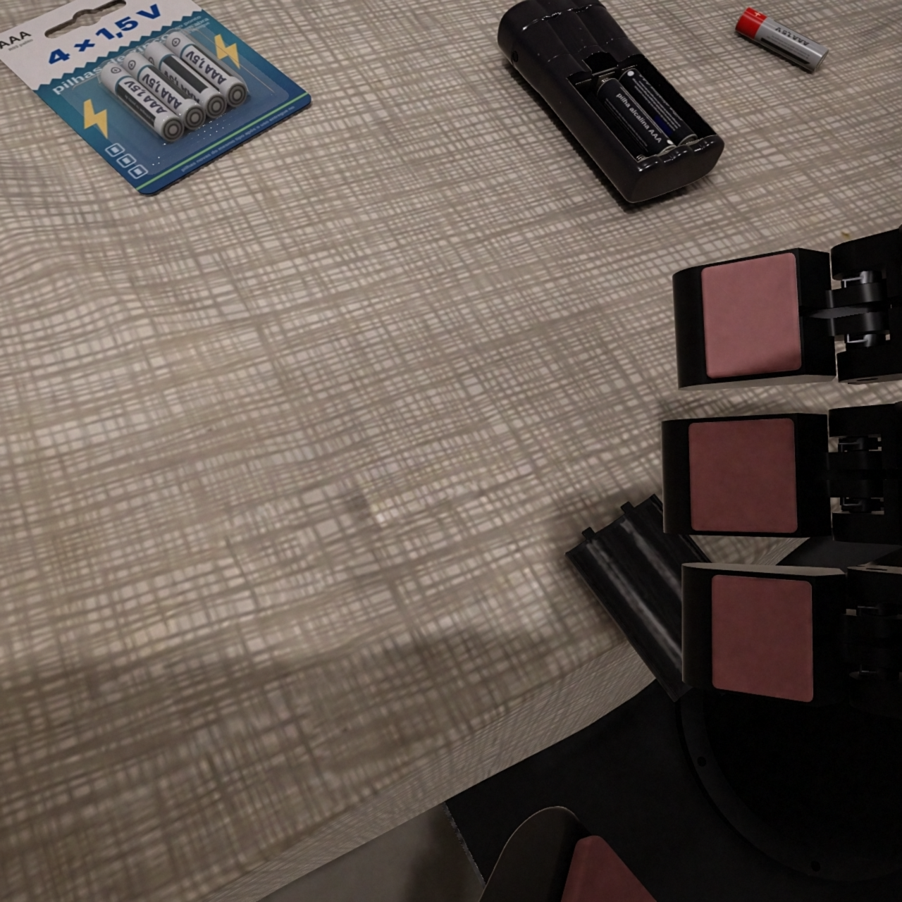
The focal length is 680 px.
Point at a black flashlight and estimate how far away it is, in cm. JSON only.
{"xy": [578, 46], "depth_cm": 28.3}
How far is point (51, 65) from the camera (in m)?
0.292
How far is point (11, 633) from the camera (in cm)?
19.3
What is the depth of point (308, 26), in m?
0.316
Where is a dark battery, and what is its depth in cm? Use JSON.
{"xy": [638, 131], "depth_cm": 27.0}
